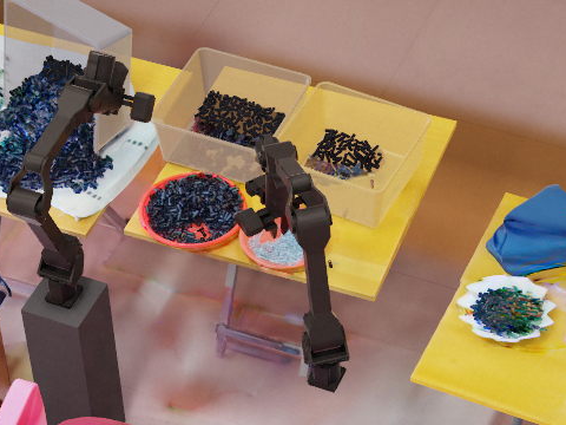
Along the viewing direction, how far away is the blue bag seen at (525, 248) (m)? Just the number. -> 4.16
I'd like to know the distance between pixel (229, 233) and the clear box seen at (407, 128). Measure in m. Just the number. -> 0.50
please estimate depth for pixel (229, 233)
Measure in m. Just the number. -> 4.27
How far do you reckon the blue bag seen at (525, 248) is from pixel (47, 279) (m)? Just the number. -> 1.05
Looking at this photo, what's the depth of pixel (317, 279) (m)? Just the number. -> 3.86
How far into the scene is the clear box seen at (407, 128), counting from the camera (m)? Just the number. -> 4.41
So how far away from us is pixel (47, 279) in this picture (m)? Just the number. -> 4.23
